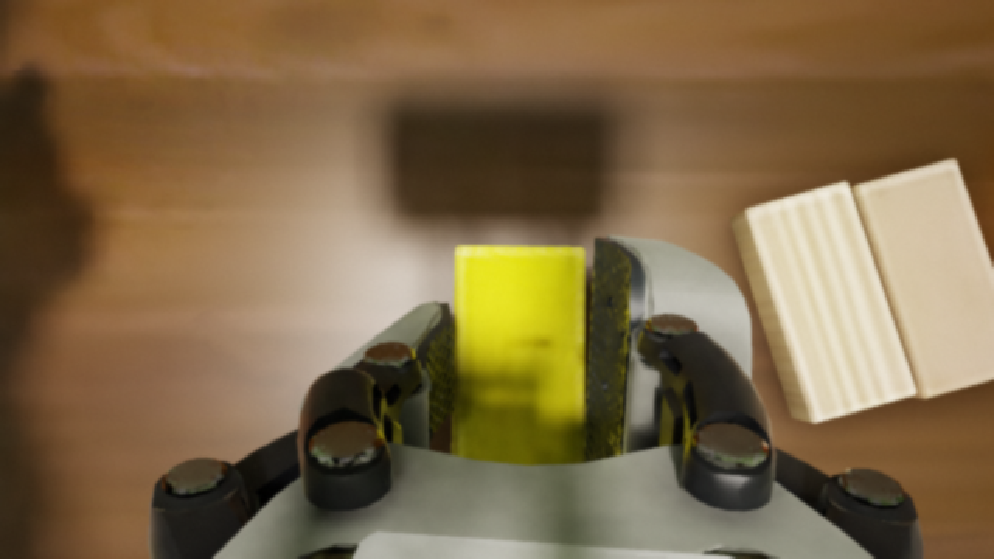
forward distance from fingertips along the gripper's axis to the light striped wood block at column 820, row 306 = 0.9 inches
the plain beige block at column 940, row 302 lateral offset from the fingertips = 4.4 inches right
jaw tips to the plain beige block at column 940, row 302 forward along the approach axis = 0.9 inches
